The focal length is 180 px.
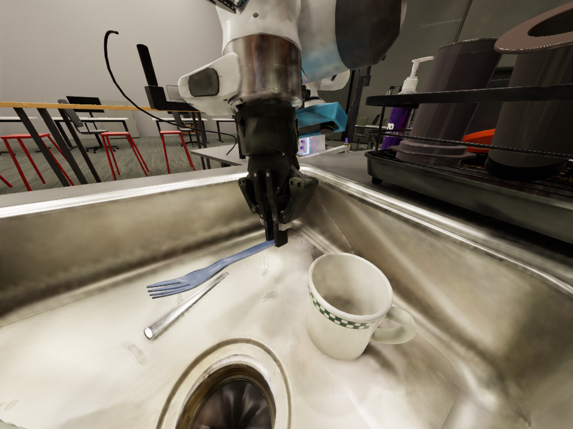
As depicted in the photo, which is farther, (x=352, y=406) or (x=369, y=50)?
(x=369, y=50)

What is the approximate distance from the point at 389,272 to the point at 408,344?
0.084 metres

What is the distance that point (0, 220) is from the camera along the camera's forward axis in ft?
0.610

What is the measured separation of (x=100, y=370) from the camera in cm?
17.8

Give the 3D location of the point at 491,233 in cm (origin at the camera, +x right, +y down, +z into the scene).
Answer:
(20.1, 1.8, 17.4)

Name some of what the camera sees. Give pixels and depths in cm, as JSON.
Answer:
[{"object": "blue plastic fork", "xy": [195, 279], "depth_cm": 18.5}, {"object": "white cup", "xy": [332, 301], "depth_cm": 24.0}, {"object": "knife", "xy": [189, 301], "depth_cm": 23.9}, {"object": "black dish rack", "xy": [516, 95], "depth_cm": 14.1}]

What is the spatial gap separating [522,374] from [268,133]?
0.316 metres

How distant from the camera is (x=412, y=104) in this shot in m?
0.318

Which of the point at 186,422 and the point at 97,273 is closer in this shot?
the point at 186,422

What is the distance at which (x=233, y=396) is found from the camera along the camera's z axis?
0.644 ft

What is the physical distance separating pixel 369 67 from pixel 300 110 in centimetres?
123.6

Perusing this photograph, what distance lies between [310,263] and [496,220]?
0.789ft

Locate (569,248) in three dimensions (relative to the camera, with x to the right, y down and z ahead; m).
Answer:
(0.264, 0.032, 0.165)

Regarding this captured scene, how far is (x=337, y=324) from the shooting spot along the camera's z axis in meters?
0.156

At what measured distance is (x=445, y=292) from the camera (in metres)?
0.200

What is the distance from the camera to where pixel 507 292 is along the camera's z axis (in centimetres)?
15.6

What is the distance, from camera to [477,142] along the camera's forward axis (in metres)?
0.254

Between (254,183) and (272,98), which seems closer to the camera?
(272,98)
